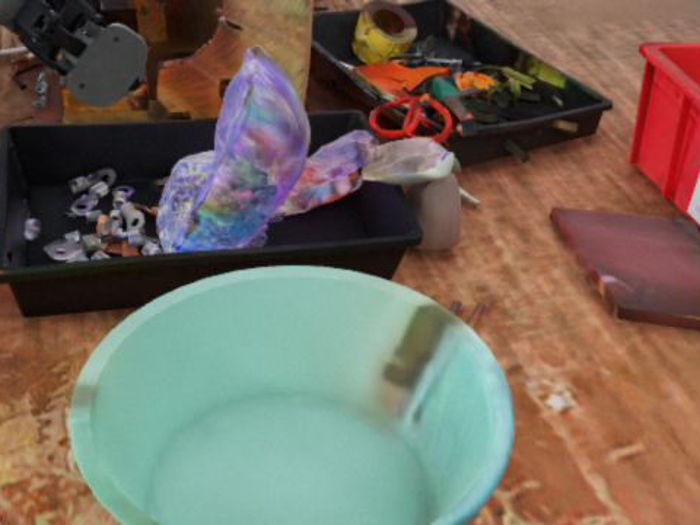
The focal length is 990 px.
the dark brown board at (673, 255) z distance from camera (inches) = 36.7
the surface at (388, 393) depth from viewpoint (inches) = 28.6
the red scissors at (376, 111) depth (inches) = 40.3
